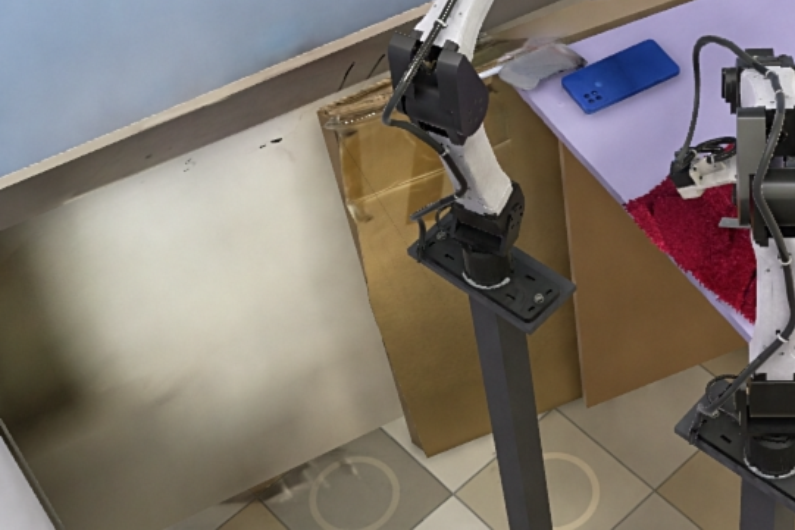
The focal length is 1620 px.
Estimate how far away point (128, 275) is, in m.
2.507
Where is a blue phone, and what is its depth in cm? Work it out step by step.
Pixel: (639, 60)
Opposite edges: (571, 97), (668, 54)
Size in the image = sqrt((668 - 571)^2 + (97 - 54)^2) = 106 px
Actual size ≈ 16.5 cm
Depth = focal length * actual size / size in the image = 1620 * 16.5 / 106 = 252.2 cm
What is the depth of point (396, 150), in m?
2.480
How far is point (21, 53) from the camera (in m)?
2.141
